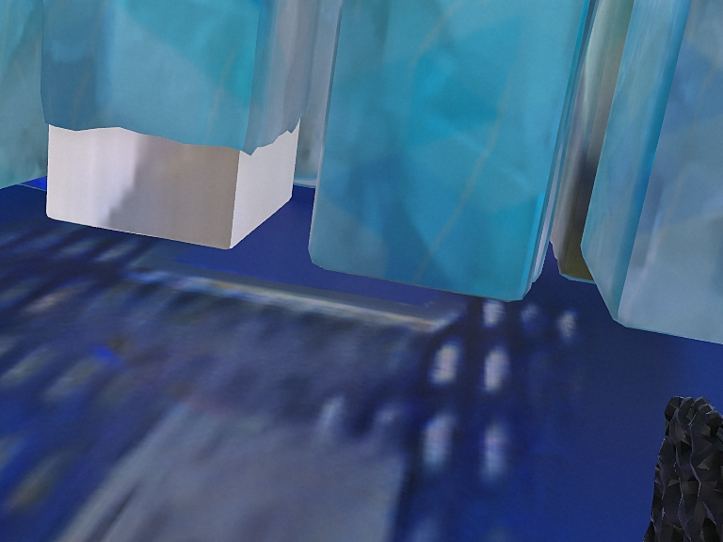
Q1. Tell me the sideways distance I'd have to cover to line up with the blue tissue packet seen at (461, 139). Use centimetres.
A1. 3.5 centimetres to the right

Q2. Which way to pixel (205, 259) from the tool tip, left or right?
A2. left

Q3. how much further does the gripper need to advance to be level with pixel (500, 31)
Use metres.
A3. 0.154 metres

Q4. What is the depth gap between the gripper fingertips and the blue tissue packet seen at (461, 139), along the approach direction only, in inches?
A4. 5.8 inches

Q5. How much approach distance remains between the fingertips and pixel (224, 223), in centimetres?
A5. 15.3 centimetres

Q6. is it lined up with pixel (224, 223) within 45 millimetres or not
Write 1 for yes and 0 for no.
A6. 0

